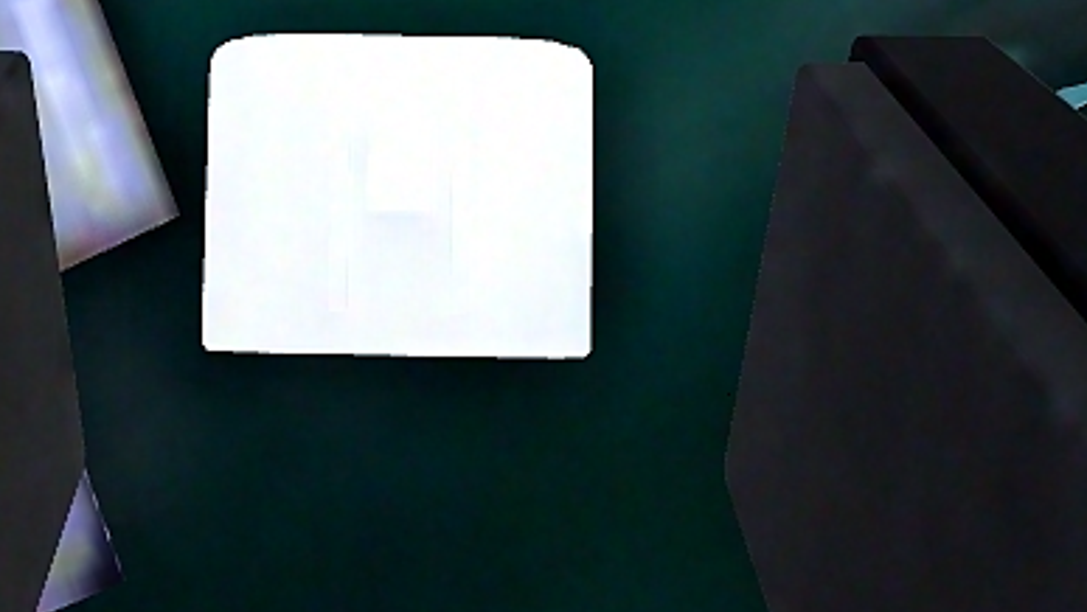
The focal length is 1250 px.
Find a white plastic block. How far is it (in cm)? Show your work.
Position in the image: (442, 181)
Edges: (208, 191), (592, 199)
Size in the image = sqrt((592 - 208)^2 + (199 - 191)^2) = 384 px
Real size: about 2.8 cm
Distance from the camera = focal length * real size / size in the image = 1250 * 2.8 / 384 = 9.1 cm
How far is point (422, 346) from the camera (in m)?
0.09
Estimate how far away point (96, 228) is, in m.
0.10
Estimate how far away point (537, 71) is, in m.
0.09
